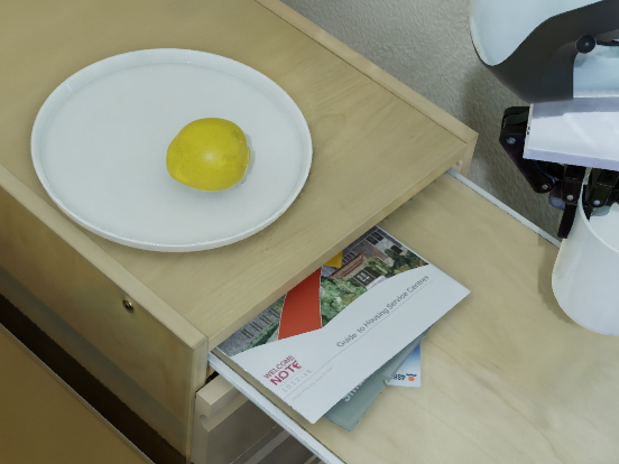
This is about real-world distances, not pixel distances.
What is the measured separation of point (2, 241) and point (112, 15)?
0.918 ft

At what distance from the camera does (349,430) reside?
1.117 m

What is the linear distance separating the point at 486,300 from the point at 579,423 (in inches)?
5.81

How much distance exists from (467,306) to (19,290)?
0.439 meters

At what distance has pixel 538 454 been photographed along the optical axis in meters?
1.129

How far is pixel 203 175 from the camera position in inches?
47.10

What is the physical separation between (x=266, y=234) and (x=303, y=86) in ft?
0.679

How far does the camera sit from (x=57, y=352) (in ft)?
4.356

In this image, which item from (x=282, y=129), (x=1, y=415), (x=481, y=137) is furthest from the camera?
(x=481, y=137)

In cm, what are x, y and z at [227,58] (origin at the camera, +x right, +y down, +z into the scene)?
(-8.3, -17.4, 134.0)

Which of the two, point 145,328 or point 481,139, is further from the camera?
point 481,139

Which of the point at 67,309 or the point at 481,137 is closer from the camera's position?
the point at 67,309

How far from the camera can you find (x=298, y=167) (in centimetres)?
126.4

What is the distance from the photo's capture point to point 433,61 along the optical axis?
1.483m

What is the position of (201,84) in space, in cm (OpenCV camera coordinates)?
(-10.8, -14.7, 132.8)

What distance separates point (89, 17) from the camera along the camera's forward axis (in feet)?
4.571

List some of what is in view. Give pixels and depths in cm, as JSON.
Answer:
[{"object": "card", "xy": [406, 376], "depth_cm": 116.7}, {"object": "yellow lemon", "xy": [224, 145], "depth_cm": 119.4}, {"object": "flat grey-green rectangle", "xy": [372, 388], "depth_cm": 115.0}]

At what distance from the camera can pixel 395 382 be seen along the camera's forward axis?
3.810 feet
